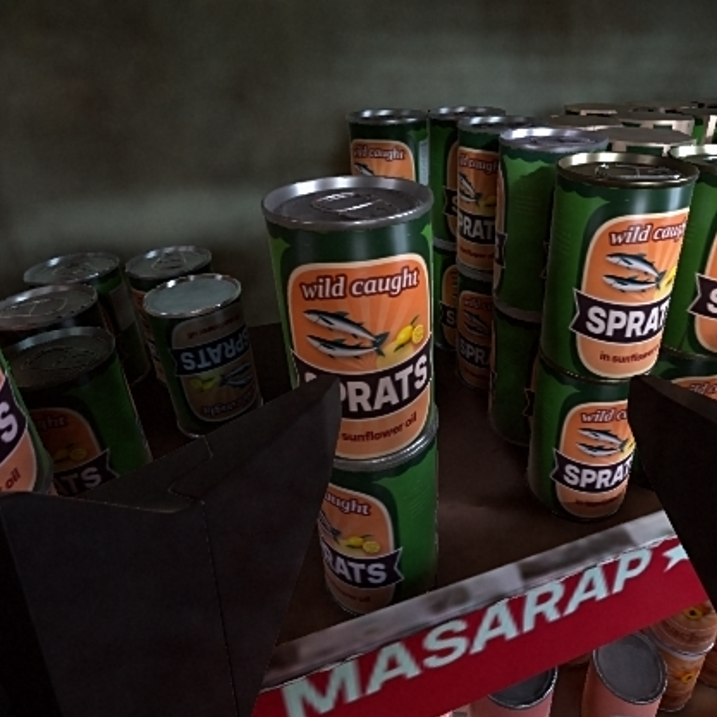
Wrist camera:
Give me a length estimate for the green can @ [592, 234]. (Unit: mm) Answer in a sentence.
The real-world length of the green can @ [592, 234] comes to approximately 101 mm.

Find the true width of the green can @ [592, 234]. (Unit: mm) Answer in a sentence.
The true width of the green can @ [592, 234] is 49 mm.

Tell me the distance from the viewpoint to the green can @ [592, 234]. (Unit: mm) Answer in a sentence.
Along the camera's viewing axis, the green can @ [592, 234] is 193 mm out.

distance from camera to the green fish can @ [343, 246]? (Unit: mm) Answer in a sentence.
Seen from the camera, the green fish can @ [343, 246] lies at a depth of 141 mm.

